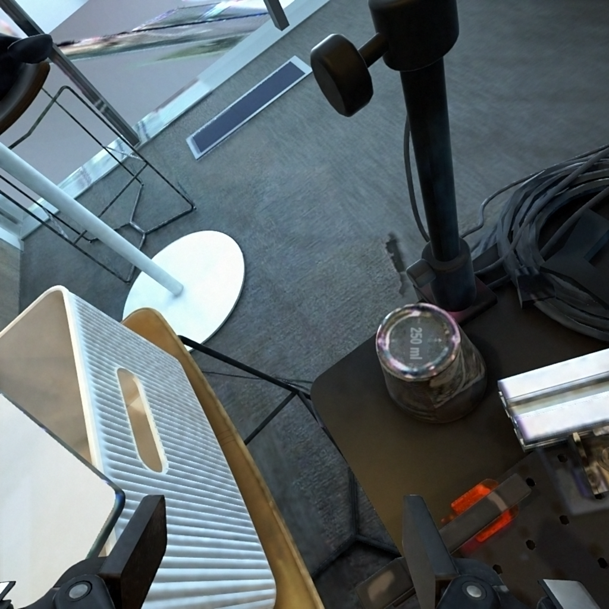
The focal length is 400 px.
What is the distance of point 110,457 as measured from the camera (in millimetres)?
236

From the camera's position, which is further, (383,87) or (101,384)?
(383,87)

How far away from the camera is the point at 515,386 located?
249 millimetres

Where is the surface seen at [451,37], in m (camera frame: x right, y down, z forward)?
(0.058, -0.106, 0.159)

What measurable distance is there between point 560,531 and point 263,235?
145.7cm

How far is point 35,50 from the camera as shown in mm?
1318

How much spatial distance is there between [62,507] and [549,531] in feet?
0.912

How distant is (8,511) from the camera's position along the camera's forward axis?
22.4 centimetres

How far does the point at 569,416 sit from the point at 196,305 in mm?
1439

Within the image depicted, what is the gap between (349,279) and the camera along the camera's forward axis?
4.333 feet

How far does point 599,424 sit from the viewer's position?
22.6cm

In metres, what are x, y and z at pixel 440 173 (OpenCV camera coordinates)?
(0.074, -0.071, 0.218)

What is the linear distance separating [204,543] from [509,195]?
1.281m

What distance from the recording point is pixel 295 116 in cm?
190.1

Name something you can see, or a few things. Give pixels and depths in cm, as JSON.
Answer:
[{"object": "cord", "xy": [559, 188], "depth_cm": 33.1}, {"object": "stool", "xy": [18, 94], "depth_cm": 139.0}, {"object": "tapered cylindrical container", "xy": [439, 354], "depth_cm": 25.4}, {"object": "round table", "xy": [183, 292], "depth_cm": 162.1}]

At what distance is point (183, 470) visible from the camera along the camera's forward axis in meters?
0.292

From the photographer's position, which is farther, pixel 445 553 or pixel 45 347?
pixel 45 347

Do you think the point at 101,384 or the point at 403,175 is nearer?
the point at 101,384
